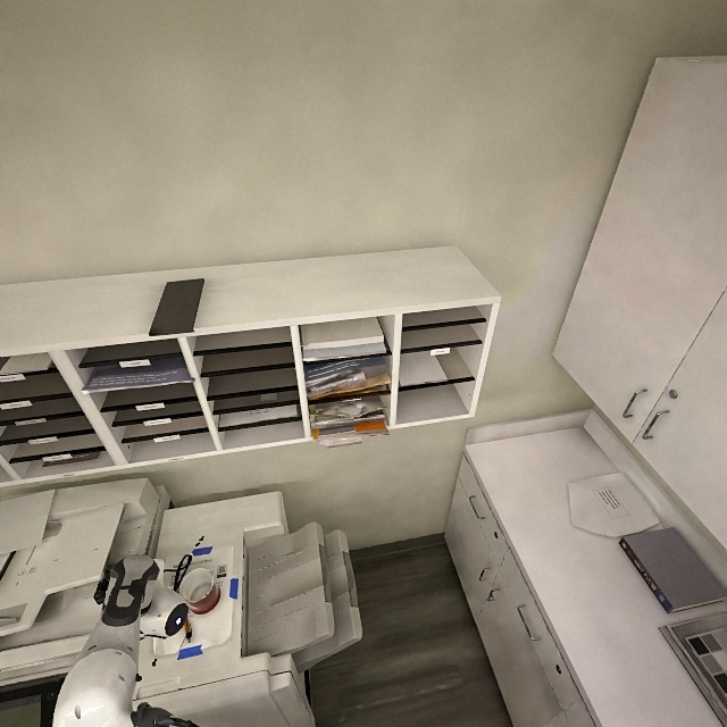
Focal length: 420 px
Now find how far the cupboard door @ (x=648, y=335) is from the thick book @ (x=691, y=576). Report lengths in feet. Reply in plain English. Going straight from the thick book @ (x=691, y=576) to the cupboard door @ (x=648, y=335) covers 3 feet.
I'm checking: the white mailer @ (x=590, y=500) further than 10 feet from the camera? no
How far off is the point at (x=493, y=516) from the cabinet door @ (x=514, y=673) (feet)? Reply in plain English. A string stretched from the cabinet door @ (x=514, y=673) to the point at (x=493, y=516) would measure 2 feet.
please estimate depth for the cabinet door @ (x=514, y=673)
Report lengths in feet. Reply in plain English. Measured from the camera, the cabinet door @ (x=514, y=673) is 5 feet away.
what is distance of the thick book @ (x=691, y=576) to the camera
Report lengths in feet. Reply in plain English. The thick book @ (x=691, y=576) appears at a camera distance of 4 feet.
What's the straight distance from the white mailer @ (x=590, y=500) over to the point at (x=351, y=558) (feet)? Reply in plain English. The vector from the white mailer @ (x=590, y=500) to the point at (x=351, y=558) has a length of 4 feet.
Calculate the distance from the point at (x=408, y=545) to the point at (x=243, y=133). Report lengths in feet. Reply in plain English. Measured point to point, the point at (x=408, y=545) and the point at (x=243, y=133) are 7 feet apart.
